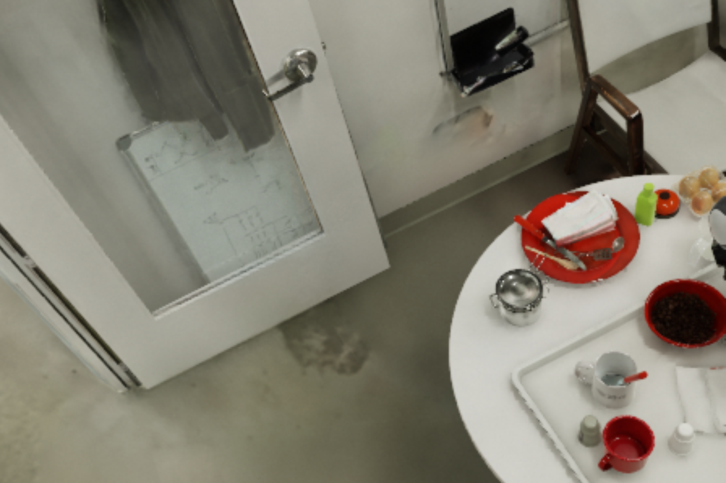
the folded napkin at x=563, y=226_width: 0.09 meters
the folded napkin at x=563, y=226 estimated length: 0.16 meters
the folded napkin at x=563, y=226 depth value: 1.95 meters
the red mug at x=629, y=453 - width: 0.09 meters
